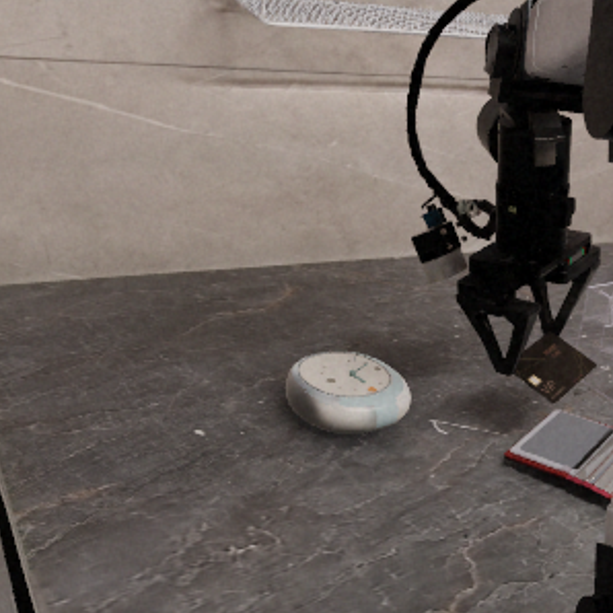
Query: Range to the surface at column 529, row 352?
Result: 757 millimetres
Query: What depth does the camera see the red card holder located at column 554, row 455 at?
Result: 708 millimetres
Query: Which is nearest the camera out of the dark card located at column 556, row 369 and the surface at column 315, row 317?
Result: the dark card located at column 556, row 369
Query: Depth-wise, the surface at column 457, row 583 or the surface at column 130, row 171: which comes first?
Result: the surface at column 457, row 583
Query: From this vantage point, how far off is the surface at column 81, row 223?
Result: 1005 millimetres
